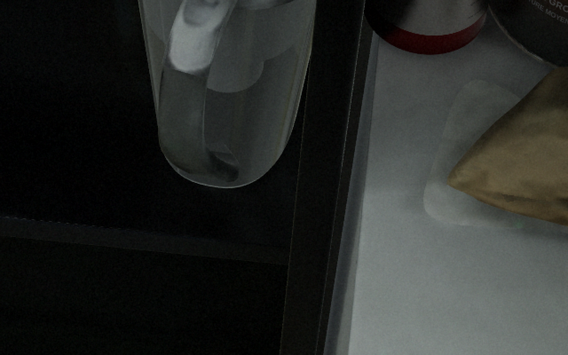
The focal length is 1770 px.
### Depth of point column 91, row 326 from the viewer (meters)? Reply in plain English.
Relative to the camera, point column 91, row 326 sits at a depth of 2.0 m.

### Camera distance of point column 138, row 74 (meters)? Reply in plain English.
Looking through the camera, point column 138, row 74 is about 1.4 m away.

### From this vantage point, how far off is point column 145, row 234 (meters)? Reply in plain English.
Looking through the camera, point column 145, row 234 is about 1.3 m away.

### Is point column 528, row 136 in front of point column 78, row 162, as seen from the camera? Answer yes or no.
yes

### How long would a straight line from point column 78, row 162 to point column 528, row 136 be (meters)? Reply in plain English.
distance from point column 78, row 162 to point column 528, row 136 is roughly 0.4 m

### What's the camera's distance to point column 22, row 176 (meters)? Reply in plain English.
Looking through the camera, point column 22, row 176 is about 1.3 m away.

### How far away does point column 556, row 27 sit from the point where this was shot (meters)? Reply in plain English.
Relative to the camera, point column 556, row 27 sits at a depth of 1.2 m.

